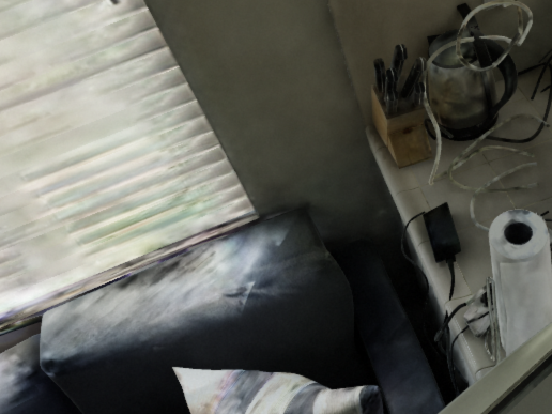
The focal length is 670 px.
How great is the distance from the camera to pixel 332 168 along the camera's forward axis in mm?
1667

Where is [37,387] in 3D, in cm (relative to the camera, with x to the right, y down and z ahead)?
(-54.6, 42.3, 164.2)

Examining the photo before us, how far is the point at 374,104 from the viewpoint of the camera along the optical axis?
4.674 feet

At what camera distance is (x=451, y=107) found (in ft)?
4.616

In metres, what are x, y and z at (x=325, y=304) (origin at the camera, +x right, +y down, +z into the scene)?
(0.114, 0.223, 1.531)

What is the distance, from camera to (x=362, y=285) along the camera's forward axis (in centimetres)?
165.1

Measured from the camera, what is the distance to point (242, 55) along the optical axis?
56.29 inches

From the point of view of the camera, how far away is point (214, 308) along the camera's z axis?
5.037 feet

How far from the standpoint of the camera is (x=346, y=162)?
5.447 feet

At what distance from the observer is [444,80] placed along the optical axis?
1.377 metres

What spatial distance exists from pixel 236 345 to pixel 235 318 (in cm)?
6.6

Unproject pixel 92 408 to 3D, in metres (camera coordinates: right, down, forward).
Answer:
(-0.423, 0.472, 1.628)

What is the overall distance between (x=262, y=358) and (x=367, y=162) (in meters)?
0.541

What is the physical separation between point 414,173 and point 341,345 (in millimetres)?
450

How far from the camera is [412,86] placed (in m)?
1.290
